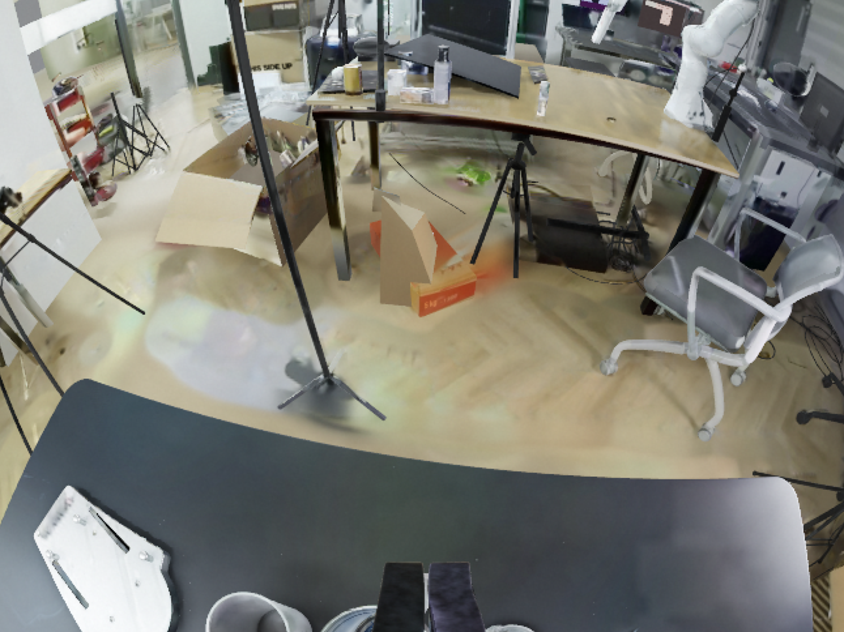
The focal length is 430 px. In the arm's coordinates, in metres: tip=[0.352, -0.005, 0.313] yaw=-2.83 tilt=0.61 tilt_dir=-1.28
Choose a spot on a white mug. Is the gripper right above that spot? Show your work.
White mug: pixel (231, 623)
Going straight down, the gripper lands at: (417, 620)
Offset right in the picture ~ -0.191 m
Offset up in the picture ~ -0.022 m
Picture right, in the arm's axes = (cos(yaw), sin(yaw)) = (cos(-2.83), sin(-2.83)) = (-0.952, -0.307)
Picture up, in the arm's axes = (-sin(yaw), cos(yaw)) = (0.307, -0.952)
Move = offset right * picture right + offset up * picture up = -0.191 * (-0.952, -0.307) + (-0.022) * (0.307, -0.952) = (0.175, 0.080) m
Target = tip + move = (0.352, -0.005) + (0.175, 0.080) = (0.527, 0.075) m
Length of the move = sqrt(0.175**2 + 0.080**2) = 0.192 m
Lined up (within 0.02 m)? 0.192 >= 0.02, so no
